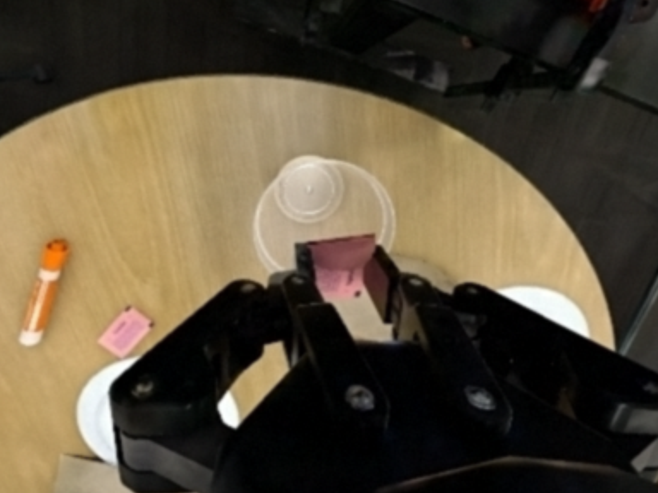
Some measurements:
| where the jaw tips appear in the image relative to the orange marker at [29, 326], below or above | above |
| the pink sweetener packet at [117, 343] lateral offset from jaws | left by 207mm |
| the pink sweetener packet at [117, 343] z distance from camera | 362mm |
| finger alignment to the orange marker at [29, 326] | left by 281mm, down by 134mm |
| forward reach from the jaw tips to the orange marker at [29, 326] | 140mm |
